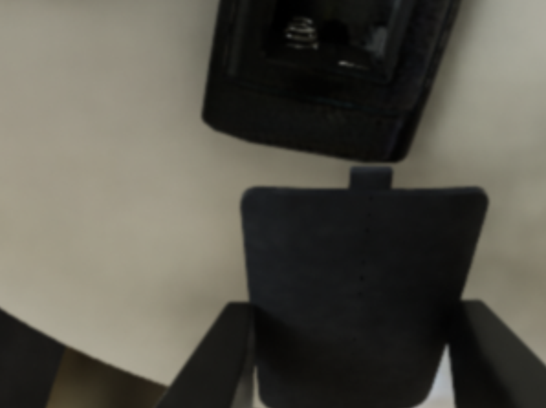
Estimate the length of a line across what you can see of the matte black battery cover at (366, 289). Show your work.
Real span ~ 3.5 cm
Opposite edges: (249, 293), (465, 286)
Span in pixels = sqrt((465 - 249)**2 + (293 - 286)**2) = 216 px
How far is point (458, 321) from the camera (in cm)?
8.8
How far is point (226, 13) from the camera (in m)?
0.088
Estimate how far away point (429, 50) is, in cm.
9.2
